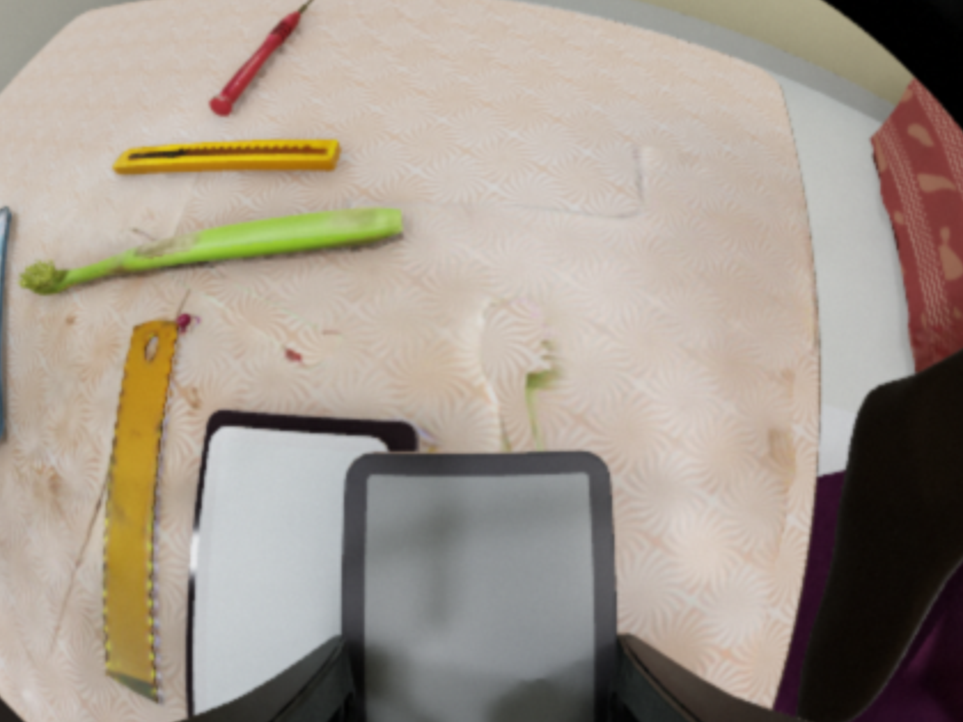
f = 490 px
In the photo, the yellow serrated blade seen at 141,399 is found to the left of the gripper.
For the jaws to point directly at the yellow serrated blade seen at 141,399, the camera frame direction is up.
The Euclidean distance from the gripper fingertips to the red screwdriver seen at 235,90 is twenty-seven centimetres.
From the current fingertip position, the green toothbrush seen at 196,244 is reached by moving eleven centimetres left, nine centimetres up and ten centimetres forward.
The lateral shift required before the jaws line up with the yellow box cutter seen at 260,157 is ten centimetres left.
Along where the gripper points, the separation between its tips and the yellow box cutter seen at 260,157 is thirteen centimetres.
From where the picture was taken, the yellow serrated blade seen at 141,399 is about fifteen centimetres away.
